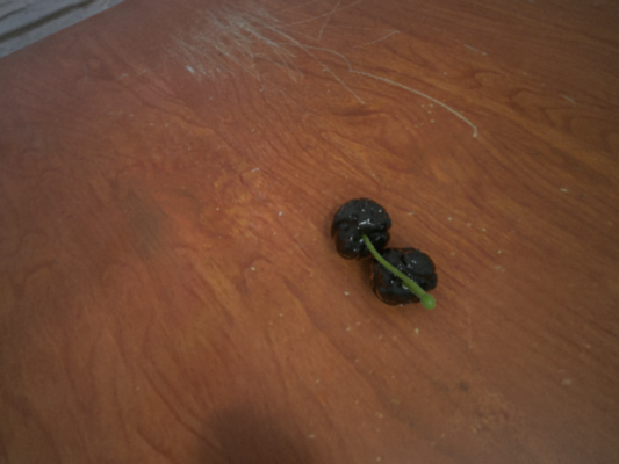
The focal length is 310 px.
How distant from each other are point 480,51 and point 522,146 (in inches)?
4.15

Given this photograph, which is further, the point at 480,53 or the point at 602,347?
the point at 480,53

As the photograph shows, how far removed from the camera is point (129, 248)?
187 millimetres

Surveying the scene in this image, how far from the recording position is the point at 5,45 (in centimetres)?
33.6

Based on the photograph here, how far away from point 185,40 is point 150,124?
5.03 inches

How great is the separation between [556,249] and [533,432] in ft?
0.28

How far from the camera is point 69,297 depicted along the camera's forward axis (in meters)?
0.17

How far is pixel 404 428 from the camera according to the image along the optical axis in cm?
12.7

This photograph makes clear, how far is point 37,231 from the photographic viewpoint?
20.1 cm

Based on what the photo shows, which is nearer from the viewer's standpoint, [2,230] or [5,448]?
[5,448]

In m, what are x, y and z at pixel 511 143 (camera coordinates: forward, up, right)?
(0.199, 0.056, 0.127)

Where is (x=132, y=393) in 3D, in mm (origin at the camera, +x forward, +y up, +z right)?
(144, -77, -84)

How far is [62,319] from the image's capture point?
16.7 centimetres

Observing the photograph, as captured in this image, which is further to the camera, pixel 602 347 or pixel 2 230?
pixel 2 230

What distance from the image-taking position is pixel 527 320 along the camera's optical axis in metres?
0.14

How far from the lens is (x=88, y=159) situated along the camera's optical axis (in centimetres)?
23.3

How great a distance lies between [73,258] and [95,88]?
0.19m

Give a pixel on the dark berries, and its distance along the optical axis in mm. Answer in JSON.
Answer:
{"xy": [371, 220], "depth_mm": 145}
